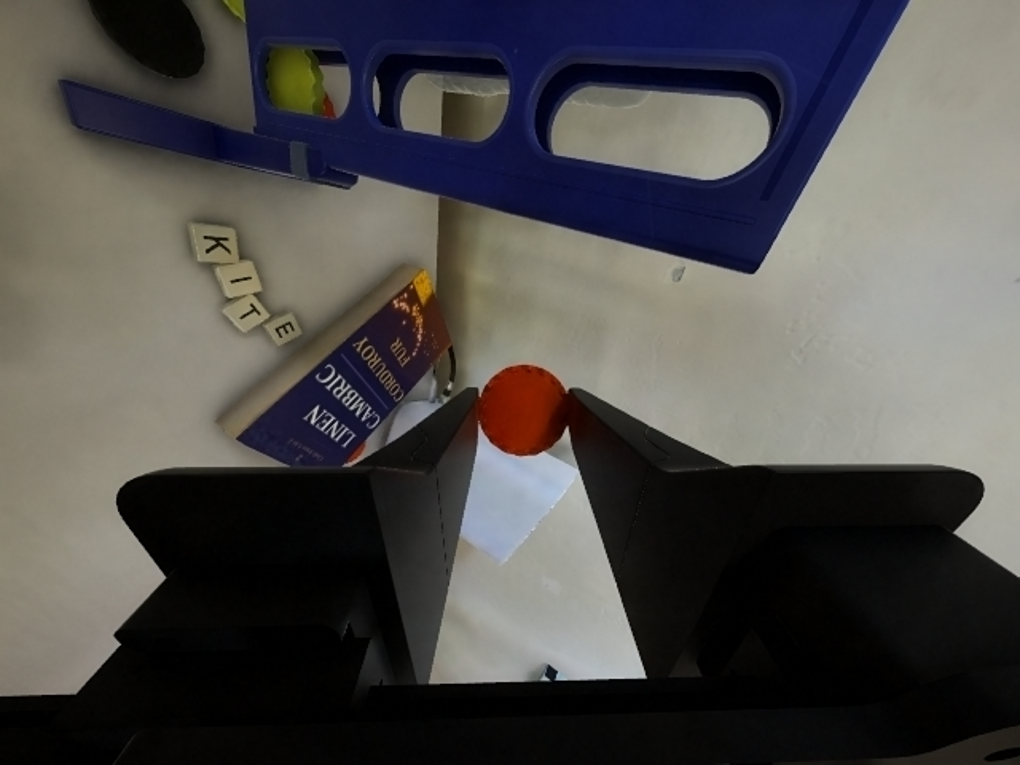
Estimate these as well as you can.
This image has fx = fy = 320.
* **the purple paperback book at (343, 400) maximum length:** 188 mm
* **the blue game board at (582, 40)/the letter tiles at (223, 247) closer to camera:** the blue game board
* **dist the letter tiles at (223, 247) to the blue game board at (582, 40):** 206 mm
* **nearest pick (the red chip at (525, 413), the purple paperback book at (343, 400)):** the red chip
